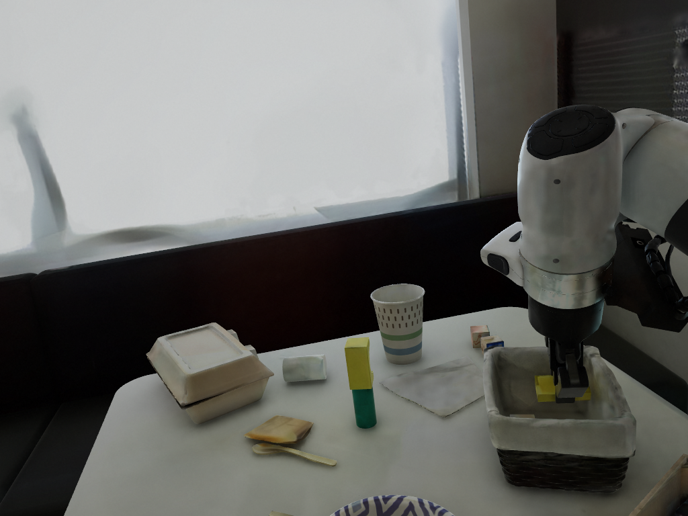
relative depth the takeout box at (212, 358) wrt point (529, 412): 5.0 inches
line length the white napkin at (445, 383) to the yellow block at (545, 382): 7.2 inches
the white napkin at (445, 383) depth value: 33.2 inches
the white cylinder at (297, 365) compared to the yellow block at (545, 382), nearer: the yellow block
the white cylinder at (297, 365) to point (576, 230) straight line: 20.7 inches
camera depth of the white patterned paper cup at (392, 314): 34.9 inches
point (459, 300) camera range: 63.7 inches
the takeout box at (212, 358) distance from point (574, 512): 20.8 inches
